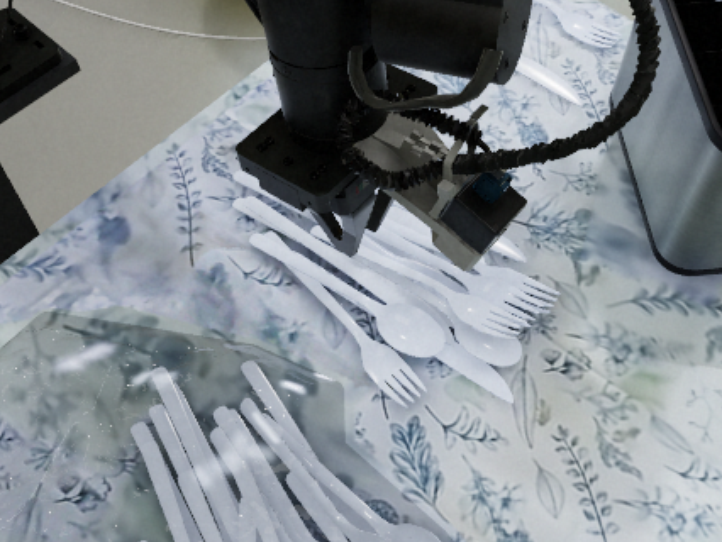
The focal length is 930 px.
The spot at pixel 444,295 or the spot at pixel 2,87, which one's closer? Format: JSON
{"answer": "spot at pixel 444,295"}
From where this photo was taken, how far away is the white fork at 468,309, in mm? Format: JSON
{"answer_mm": 599}
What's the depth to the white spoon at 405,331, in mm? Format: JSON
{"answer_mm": 597}
